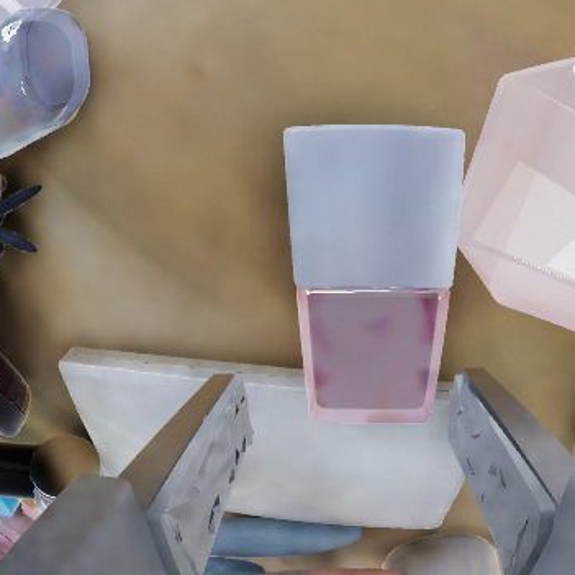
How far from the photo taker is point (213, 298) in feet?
0.319

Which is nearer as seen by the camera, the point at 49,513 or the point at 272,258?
the point at 49,513

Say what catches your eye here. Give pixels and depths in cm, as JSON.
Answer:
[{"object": "small bottle", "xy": [366, 380], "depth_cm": 7.1}, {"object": "dark round compact", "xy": [5, 408], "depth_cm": 9.0}, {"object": "square pink bottle", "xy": [549, 239], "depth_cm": 4.3}]

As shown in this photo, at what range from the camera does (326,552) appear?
15.0 cm

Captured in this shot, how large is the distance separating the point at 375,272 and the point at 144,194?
0.201 feet

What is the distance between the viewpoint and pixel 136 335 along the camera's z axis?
0.107 m

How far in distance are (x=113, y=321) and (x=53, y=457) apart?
69mm

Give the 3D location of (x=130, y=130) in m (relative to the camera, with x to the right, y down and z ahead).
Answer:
(-0.039, -0.040, 0.081)

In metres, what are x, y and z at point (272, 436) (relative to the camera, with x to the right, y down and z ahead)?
(-0.005, 0.043, 0.103)

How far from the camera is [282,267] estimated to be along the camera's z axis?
0.296ft

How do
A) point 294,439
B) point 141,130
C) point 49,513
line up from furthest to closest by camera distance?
point 294,439
point 141,130
point 49,513

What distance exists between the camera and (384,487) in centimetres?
10.6

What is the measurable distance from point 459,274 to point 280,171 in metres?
0.048

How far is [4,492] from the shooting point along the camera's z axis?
12.0 cm

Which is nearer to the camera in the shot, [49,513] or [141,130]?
[49,513]

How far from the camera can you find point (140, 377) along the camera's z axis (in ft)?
0.332

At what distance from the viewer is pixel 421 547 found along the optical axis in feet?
0.413

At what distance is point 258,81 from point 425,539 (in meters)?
0.181
